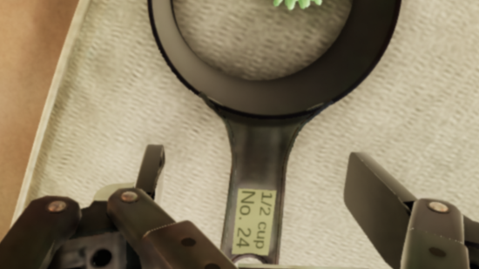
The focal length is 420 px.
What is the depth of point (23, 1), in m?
0.602
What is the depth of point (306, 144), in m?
0.195
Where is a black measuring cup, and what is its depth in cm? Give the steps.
Position in the image: (252, 104)
Endpoints: (169, 68), (374, 68)
Apparent size = 374 - 169 = 205 px
Physical size ≈ 7.3 cm
Depth = focal length · physical size / apparent size = 420 · 7.3 / 205 = 15.0 cm
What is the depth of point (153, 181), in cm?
13.0
